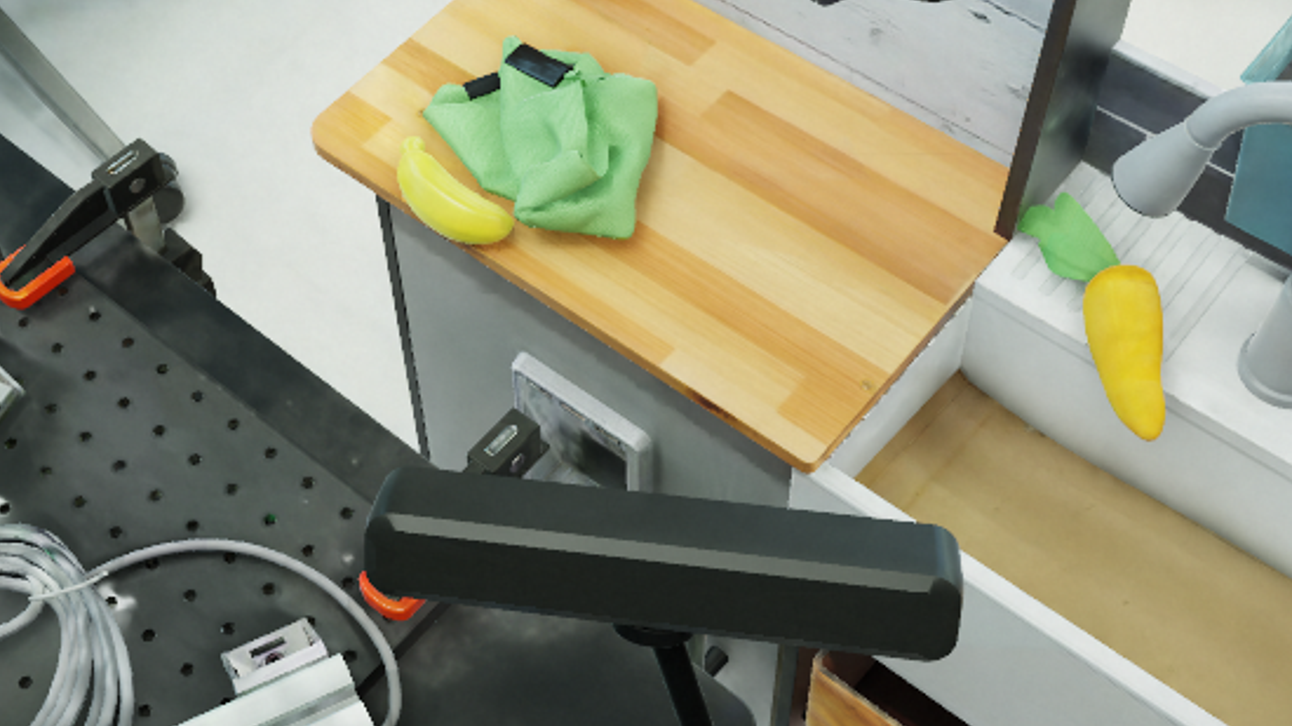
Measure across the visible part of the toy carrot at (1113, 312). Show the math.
Physical span ≈ 4.4 cm
Endpoints: (1085, 327), (1158, 289)
Span in the image = √((1158 − 1085)² + (327 − 289)²) = 82 px
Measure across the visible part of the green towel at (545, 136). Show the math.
Physical span ≈ 14.9 cm
Endpoints: (425, 110), (648, 159)
Span in the image = √((648 − 425)² + (159 − 110)²) = 228 px
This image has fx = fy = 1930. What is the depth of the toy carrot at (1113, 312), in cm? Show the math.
Distance from the camera = focal length × physical span ÷ span in the image = 1930 × 4.4 ÷ 82 = 103.6 cm
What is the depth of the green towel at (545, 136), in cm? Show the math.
Distance from the camera = focal length × physical span ÷ span in the image = 1930 × 14.9 ÷ 228 = 126.1 cm
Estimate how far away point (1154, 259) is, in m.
1.119
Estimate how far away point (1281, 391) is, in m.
1.042
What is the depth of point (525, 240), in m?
1.165
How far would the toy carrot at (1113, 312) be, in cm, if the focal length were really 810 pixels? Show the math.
Distance from the camera = focal length × physical span ÷ span in the image = 810 × 4.4 ÷ 82 = 43.5 cm
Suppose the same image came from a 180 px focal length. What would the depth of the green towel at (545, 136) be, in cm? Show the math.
Distance from the camera = focal length × physical span ÷ span in the image = 180 × 14.9 ÷ 228 = 11.8 cm
